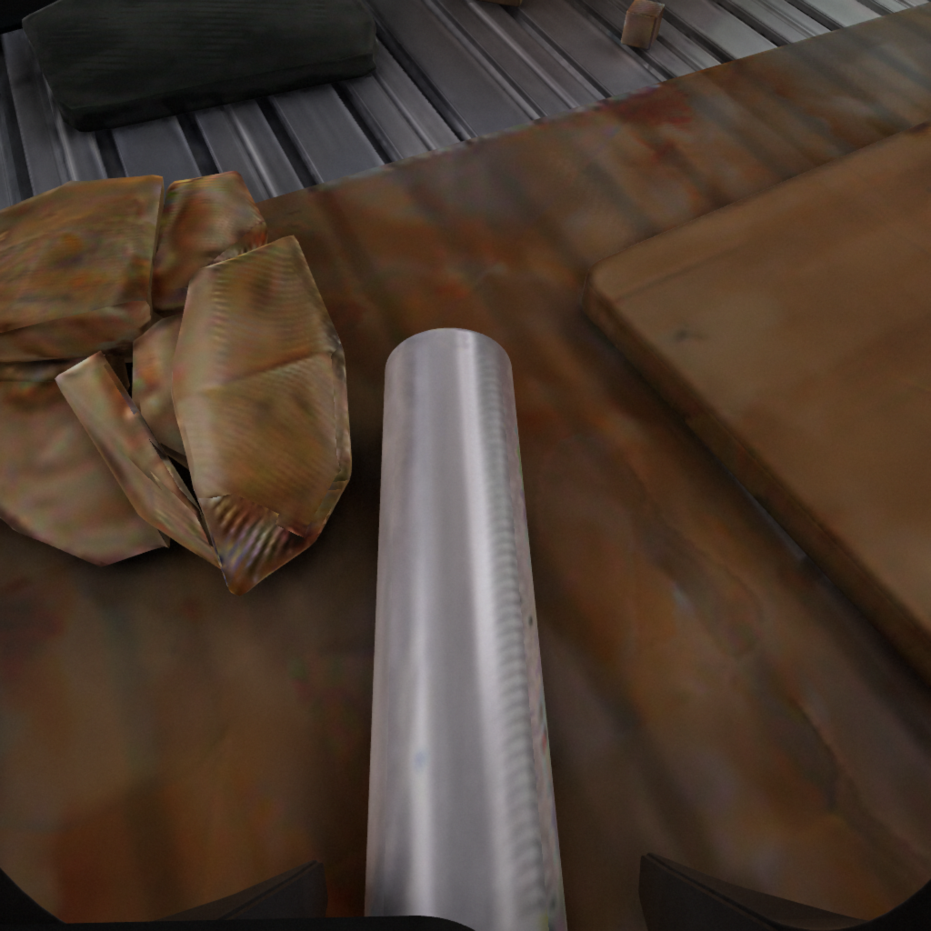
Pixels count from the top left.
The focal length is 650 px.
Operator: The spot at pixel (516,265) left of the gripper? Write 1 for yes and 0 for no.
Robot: 0
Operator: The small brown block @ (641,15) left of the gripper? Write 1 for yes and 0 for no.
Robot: 0
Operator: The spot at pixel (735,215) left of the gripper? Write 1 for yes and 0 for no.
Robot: 0
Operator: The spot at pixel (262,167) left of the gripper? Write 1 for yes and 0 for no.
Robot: 1
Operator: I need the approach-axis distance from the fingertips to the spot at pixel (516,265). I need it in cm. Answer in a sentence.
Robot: Counting only the direction the gripper points, the spot at pixel (516,265) is ahead of the jaw tips by 17.8 cm.
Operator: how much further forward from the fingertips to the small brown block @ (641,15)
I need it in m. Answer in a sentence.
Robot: Looking down the gripper's axis, the fingertips are behind the small brown block @ (641,15) by 0.305 m.
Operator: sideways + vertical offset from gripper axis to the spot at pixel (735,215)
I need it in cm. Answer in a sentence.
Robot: To line the gripper up with the spot at pixel (735,215) in its own frame, it should move 10.5 cm right and 13.9 cm up.
